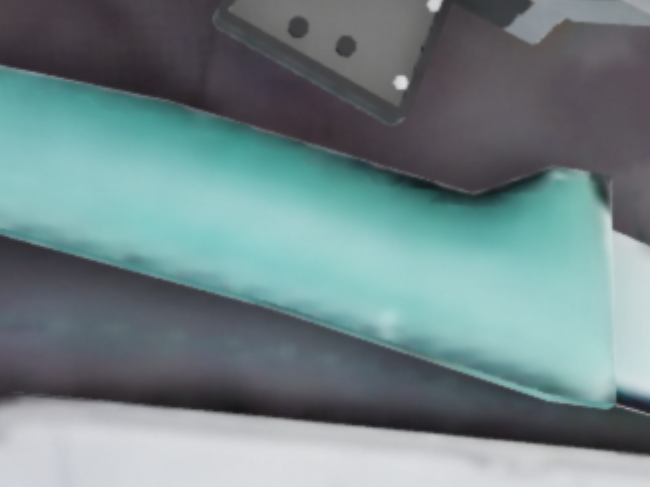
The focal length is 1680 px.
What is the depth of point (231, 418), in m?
0.228
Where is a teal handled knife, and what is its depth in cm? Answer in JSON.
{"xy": [470, 287], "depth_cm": 23.7}
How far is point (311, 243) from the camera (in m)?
0.234
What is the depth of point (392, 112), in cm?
22.9
